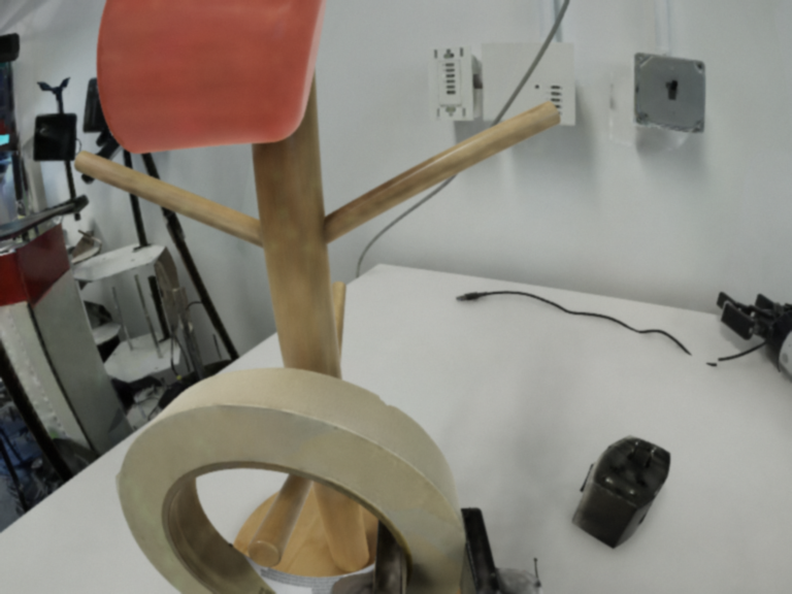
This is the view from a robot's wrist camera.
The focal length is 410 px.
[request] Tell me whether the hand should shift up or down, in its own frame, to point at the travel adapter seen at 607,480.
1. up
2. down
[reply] 2.
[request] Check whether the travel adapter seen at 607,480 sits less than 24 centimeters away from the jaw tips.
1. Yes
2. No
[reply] 1.
